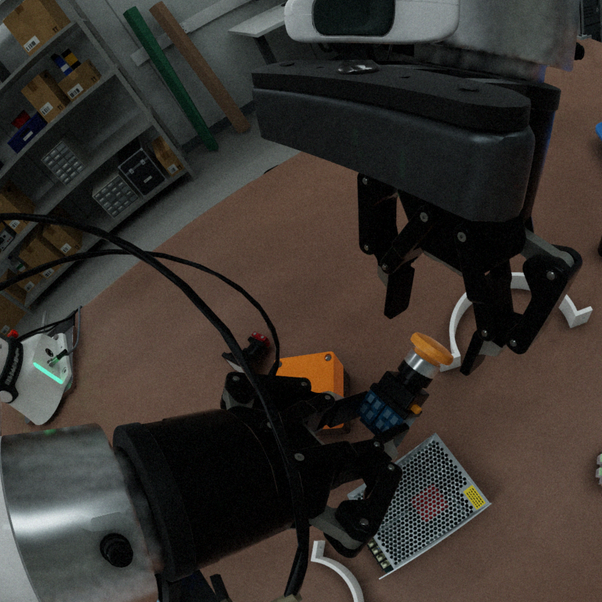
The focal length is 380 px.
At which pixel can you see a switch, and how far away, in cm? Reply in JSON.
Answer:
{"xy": [397, 408], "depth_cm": 24.5}

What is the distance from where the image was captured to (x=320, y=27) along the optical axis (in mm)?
117

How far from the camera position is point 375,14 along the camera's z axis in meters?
0.110

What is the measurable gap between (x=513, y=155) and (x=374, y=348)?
0.398 meters

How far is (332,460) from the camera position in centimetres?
18.9

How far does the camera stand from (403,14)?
10.7 cm

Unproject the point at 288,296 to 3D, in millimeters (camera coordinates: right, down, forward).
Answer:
(-19, -6, 562)

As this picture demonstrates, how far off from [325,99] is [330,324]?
408 millimetres

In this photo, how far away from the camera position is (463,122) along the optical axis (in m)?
0.076

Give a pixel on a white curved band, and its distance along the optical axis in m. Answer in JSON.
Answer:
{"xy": [466, 303], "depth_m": 0.425}

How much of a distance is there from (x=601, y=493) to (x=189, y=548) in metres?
0.386

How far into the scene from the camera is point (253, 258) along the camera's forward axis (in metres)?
0.642

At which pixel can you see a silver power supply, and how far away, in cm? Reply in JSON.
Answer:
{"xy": [428, 498], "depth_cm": 30.2}

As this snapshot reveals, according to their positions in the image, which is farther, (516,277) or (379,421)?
(516,277)

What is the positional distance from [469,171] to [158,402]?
57.0 cm

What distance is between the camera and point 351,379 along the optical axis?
0.449 metres

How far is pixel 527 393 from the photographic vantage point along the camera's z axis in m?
0.352

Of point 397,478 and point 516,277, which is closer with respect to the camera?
point 397,478

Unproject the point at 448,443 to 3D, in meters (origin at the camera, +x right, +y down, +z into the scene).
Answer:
(0.158, 0.152, 0.360)

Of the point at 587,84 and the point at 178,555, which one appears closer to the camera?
the point at 178,555
